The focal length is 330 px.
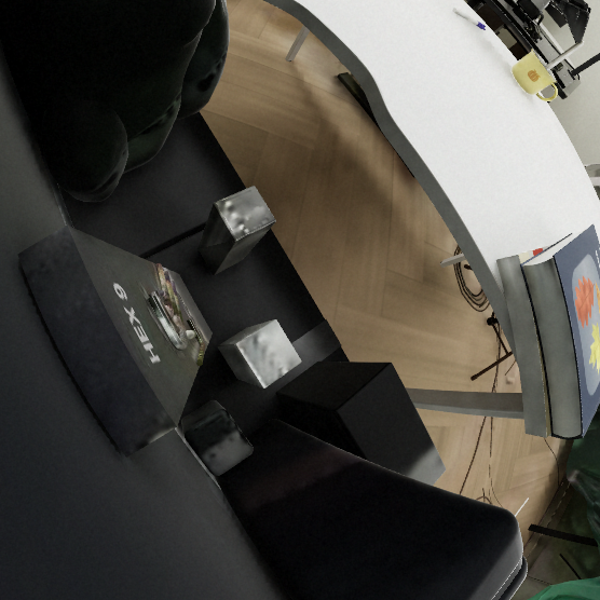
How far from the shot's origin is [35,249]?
0.321 ft

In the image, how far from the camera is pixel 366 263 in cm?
113.6

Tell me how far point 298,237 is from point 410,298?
1.616ft

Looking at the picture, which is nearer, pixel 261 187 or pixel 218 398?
pixel 218 398

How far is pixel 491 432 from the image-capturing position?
4.260 ft

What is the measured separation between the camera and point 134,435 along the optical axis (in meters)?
0.107

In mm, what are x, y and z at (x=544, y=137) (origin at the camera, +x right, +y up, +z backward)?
(537, 340, -507)

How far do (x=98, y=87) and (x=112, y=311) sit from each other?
0.747 feet

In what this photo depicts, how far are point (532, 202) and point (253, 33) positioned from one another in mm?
1412

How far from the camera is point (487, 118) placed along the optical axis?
1.268 ft

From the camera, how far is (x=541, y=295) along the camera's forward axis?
0.268 meters

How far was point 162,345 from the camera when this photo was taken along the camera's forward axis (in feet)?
0.528

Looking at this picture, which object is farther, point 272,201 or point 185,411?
point 272,201

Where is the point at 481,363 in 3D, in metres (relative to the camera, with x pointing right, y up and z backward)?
(0.832, -0.296, -1.323)

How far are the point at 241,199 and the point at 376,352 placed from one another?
893mm

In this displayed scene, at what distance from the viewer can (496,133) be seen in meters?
0.389

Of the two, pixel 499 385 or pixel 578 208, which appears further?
pixel 499 385
